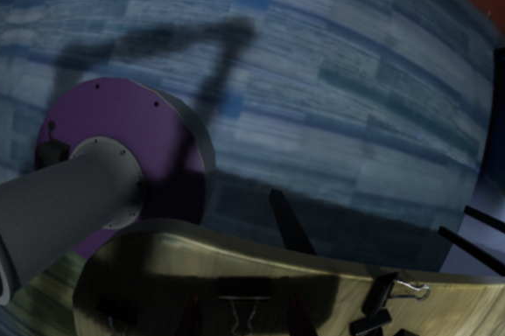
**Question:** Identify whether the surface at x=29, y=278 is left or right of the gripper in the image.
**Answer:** left

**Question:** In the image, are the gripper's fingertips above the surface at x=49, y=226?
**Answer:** No.

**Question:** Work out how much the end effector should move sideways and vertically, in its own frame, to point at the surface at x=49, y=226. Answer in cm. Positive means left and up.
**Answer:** [+28.6, -3.5]

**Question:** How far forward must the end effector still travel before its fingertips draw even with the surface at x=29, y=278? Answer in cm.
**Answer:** 9.1

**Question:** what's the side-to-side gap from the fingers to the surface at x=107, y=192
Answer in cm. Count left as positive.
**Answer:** +27.9

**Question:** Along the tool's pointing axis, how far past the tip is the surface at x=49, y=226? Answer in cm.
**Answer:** 15.1

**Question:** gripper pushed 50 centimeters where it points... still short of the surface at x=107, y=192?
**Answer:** No.

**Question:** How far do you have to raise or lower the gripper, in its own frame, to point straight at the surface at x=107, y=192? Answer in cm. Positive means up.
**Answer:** -3.2

